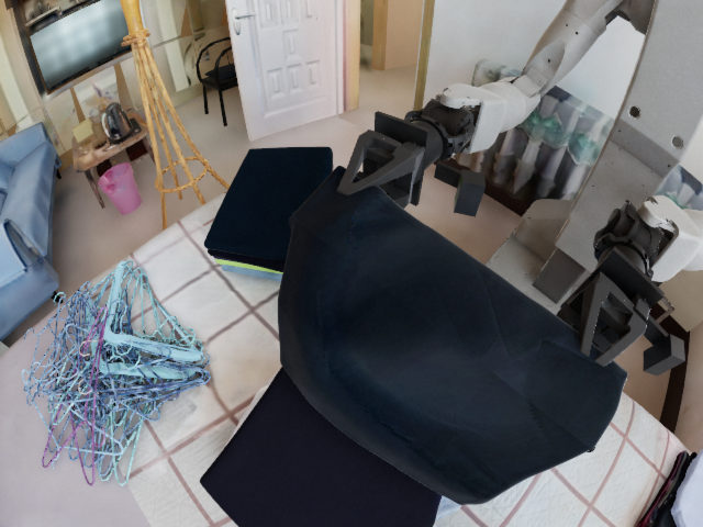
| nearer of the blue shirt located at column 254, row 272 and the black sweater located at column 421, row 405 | The black sweater. |
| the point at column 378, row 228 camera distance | 0.247 m. |
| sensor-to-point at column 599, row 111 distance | 0.917 m. |
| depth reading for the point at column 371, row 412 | 0.233 m. |
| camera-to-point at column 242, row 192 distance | 0.660 m. |
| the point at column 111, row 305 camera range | 0.582 m. |
